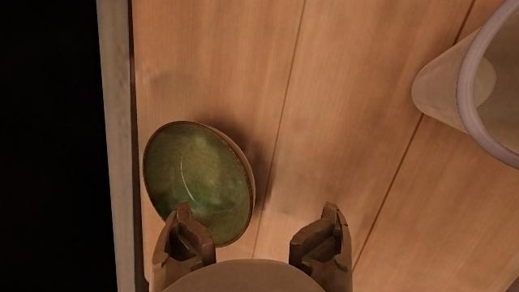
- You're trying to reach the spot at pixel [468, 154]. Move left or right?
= right
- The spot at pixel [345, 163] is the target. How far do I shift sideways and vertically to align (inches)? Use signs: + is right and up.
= (4.6, 1.1)
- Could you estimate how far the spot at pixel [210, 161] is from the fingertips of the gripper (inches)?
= 5.8
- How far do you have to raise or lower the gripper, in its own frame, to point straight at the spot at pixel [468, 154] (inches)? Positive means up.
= 2.0
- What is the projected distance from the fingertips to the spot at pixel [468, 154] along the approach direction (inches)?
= 0.5
